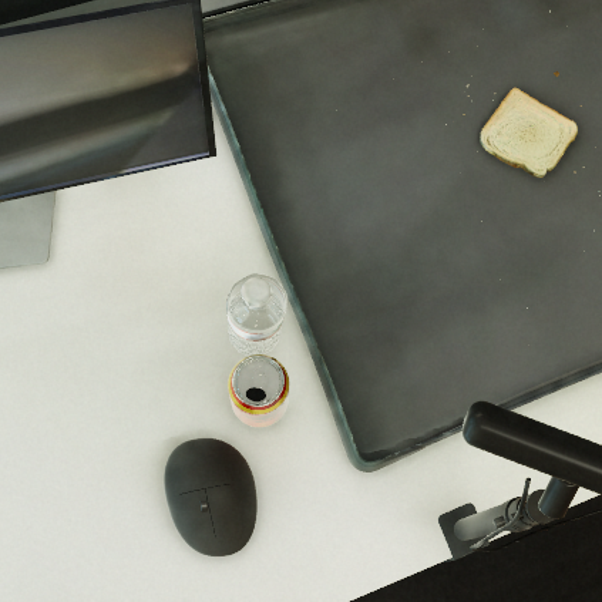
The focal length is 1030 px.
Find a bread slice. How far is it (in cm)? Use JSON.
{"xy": [541, 145], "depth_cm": 136.5}
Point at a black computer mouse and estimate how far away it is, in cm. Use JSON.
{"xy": [197, 484], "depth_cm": 112.7}
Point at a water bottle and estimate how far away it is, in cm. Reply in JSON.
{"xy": [251, 329], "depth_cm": 109.6}
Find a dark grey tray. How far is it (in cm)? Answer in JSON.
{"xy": [426, 255], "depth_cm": 130.7}
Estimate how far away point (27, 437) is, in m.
1.18
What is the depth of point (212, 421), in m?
1.21
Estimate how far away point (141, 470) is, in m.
1.18
